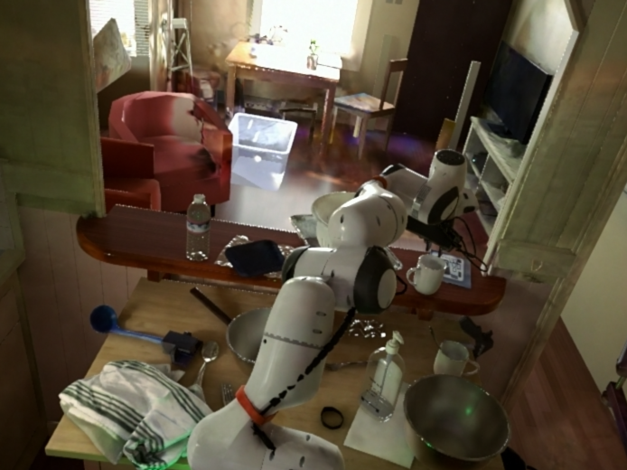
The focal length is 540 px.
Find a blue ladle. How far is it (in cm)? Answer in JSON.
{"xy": [107, 320], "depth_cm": 151.6}
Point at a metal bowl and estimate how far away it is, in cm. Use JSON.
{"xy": [479, 432], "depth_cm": 137.0}
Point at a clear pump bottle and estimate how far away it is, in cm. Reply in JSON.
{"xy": [380, 400], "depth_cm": 134.8}
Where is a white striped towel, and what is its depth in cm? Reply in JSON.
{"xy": [100, 401], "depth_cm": 124.4}
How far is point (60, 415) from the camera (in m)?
2.170
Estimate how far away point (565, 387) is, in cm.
300.0
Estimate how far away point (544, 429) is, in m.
2.713
